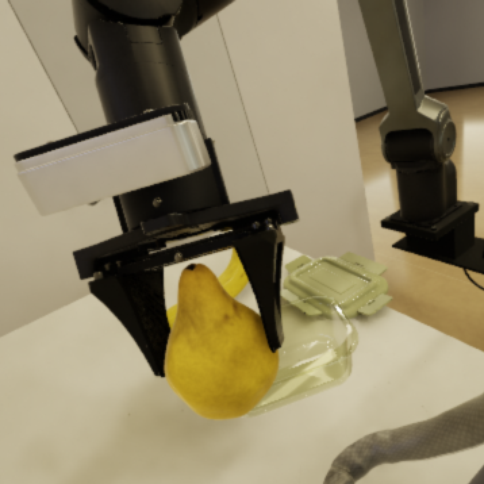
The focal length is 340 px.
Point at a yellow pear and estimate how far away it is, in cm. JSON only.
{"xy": [233, 349], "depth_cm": 19.3}
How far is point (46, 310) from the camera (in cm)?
80.8
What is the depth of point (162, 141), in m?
0.13
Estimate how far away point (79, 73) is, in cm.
72.0
